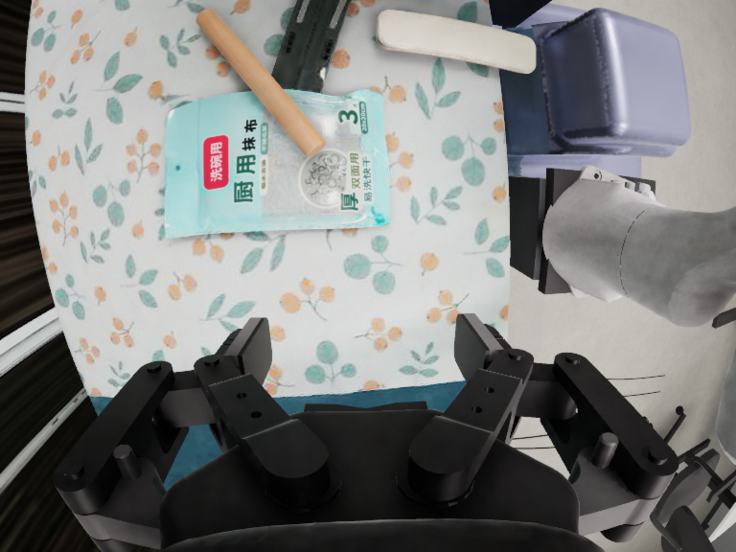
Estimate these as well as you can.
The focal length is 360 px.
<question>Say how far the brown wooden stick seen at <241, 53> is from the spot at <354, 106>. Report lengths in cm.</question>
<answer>14.3cm</answer>
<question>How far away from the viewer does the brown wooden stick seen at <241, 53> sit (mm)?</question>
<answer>330mm</answer>
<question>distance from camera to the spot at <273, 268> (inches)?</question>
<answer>17.3in</answer>
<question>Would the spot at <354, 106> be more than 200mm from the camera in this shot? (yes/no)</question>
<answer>Yes</answer>
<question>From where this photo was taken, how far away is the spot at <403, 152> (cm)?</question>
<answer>41.0cm</answer>
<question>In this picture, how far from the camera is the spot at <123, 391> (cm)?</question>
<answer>8.3cm</answer>
